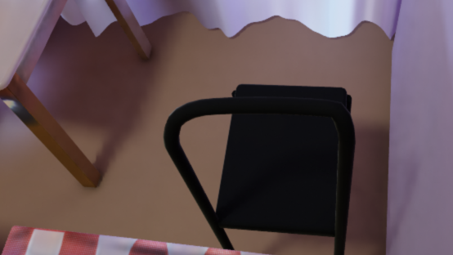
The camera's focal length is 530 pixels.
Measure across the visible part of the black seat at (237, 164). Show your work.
True size ≈ 20.9 cm
Endpoints: (171, 158), (352, 176)
Apparent size = √((352 - 171)² + (176 - 158)²) = 182 px
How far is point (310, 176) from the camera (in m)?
0.83
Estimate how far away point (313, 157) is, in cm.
85.0
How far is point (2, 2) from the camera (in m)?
0.95
